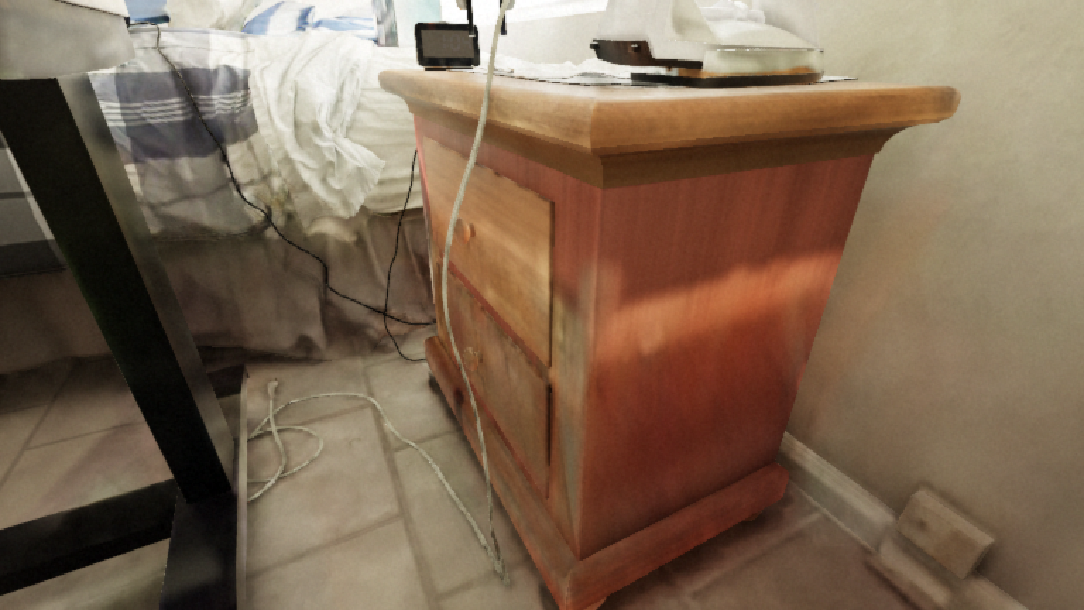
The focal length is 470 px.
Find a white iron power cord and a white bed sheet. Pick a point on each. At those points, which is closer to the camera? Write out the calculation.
White iron power cord: at (474, 151), depth ≈ 42.5 cm
White bed sheet: at (295, 116), depth ≈ 88.4 cm
Comparison: 42.5 < 88.4
Answer: white iron power cord
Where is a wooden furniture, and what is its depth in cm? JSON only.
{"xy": [504, 380], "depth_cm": 65.3}
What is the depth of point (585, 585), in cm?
56.0
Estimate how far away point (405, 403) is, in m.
0.992
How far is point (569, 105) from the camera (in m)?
0.309
